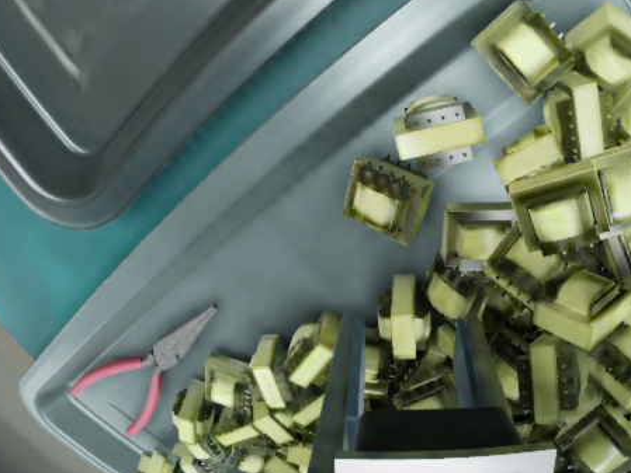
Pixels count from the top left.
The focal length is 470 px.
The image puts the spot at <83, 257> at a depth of 19.9 cm.
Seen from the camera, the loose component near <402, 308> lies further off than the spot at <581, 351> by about 3.5 cm.
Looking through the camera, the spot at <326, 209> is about 16.8 cm away.
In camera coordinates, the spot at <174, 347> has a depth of 20.3 cm.
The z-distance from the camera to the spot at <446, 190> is 15.6 cm.
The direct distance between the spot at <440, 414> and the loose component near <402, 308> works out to 9.3 cm.
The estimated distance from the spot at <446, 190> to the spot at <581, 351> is 7.1 cm.
